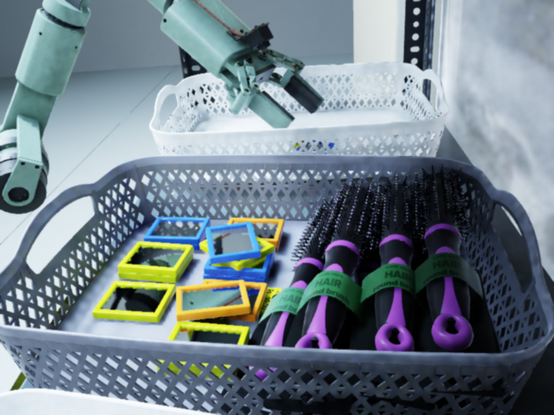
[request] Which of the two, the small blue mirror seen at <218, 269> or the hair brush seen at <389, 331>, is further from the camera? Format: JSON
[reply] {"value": "small blue mirror"}
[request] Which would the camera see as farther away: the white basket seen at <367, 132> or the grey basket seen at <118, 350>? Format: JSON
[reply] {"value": "white basket"}
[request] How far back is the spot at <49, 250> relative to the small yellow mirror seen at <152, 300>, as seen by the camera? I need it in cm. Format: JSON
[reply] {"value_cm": 188}
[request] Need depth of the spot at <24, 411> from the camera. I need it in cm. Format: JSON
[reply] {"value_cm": 25}
